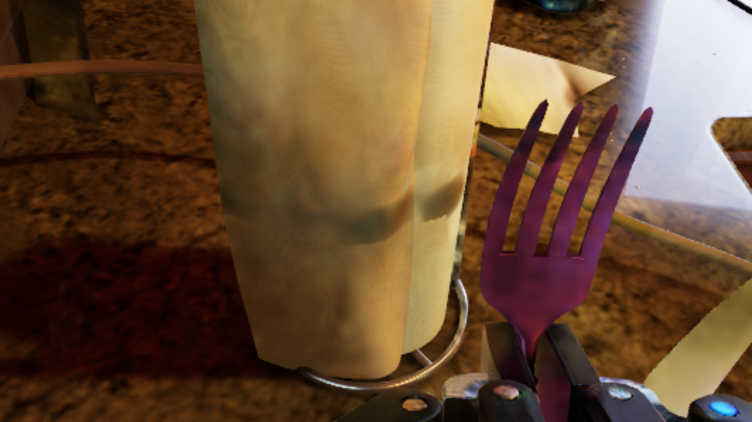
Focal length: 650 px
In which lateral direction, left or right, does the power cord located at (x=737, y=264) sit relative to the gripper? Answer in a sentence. The side of the gripper that the power cord located at (x=737, y=264) is on is the right.
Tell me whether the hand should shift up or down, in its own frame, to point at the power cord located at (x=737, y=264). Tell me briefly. The gripper should go down.
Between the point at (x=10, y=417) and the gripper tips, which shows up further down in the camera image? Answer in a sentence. The point at (x=10, y=417) is further down in the camera image.
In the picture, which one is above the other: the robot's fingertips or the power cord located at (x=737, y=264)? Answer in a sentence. In the picture, the power cord located at (x=737, y=264) is above the robot's fingertips.
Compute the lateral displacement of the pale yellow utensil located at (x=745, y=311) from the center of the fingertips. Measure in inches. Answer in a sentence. The lateral shift required before the jaws line up with the pale yellow utensil located at (x=745, y=311) is 2.6 in to the right.
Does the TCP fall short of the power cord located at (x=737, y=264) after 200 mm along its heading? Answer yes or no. yes
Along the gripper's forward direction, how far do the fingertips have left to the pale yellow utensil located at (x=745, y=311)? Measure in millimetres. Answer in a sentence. The along-axis distance from the fingertips to the pale yellow utensil located at (x=745, y=311) works out to 14 mm.
